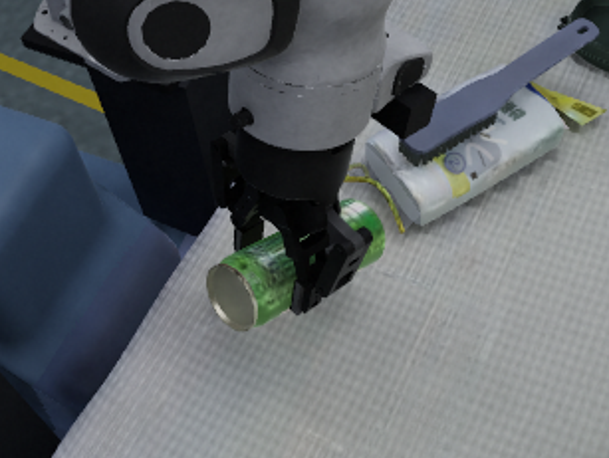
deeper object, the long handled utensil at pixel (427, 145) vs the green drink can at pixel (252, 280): long handled utensil
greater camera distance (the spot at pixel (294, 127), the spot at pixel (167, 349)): spot at pixel (167, 349)
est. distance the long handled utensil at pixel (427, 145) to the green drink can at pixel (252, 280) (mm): 246
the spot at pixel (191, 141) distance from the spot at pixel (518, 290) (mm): 434
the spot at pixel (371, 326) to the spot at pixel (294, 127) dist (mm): 316
